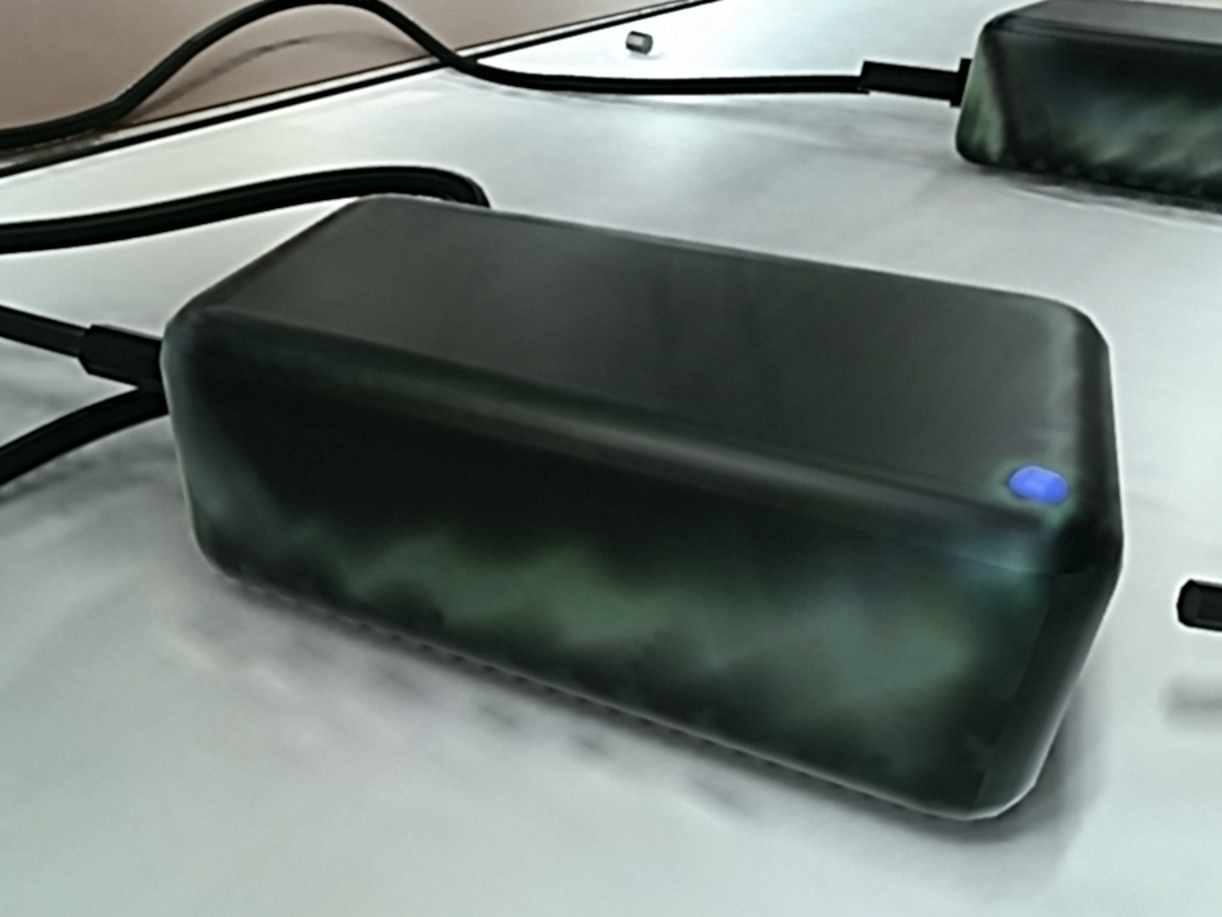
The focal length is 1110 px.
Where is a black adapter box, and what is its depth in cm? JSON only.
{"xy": [668, 506], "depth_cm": 8.8}
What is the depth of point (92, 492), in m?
0.136
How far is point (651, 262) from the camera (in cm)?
11.7
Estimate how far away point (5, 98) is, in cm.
26.9
